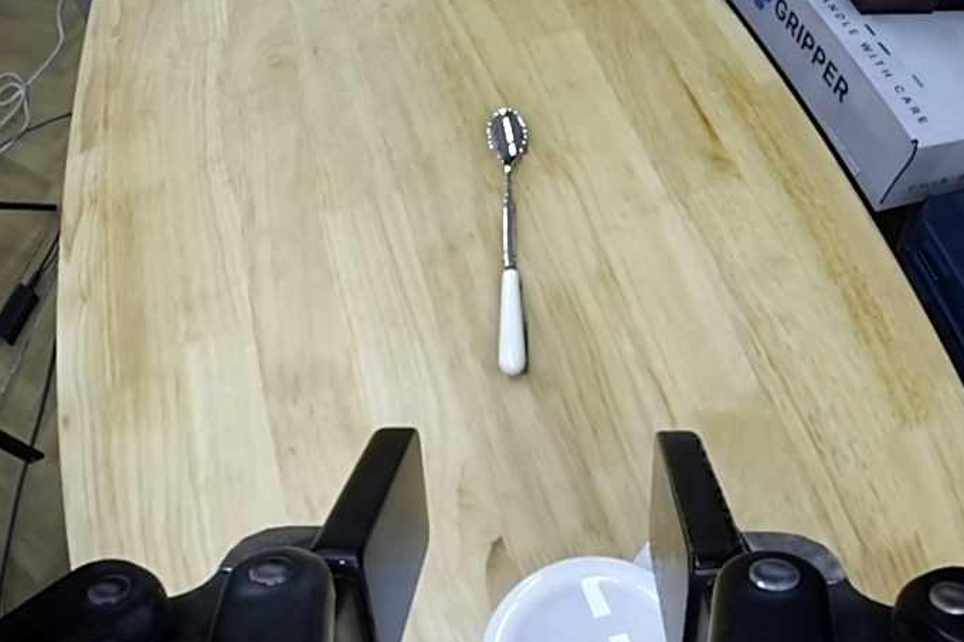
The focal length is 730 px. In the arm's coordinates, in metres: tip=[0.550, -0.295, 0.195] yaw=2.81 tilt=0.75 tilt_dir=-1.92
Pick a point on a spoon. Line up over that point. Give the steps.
Spoon: at (506, 128)
Where the gripper would land: (543, 567)
Gap right in the picture ~ -0.029 m
Gap up in the picture ~ 0.280 m
Picture right, in the arm's axes = (cos(yaw), sin(yaw)) = (cos(2.81), sin(2.81)) = (-0.946, 0.326)
Picture up, in the arm's axes = (-sin(yaw), cos(yaw)) = (-0.326, -0.946)
Move = gap right * picture right + gap up * picture up = -0.029 * (-0.946, 0.326) + 0.280 * (-0.326, -0.946) = (-0.064, -0.274) m
Goal = tip + move = (0.550, -0.295) + (-0.064, -0.274) = (0.486, -0.569) m
Length of the move = sqrt((-0.064)**2 + (-0.274)**2) = 0.281 m
Already lined up (within 0.02 m)? 0.281 >= 0.02, so no
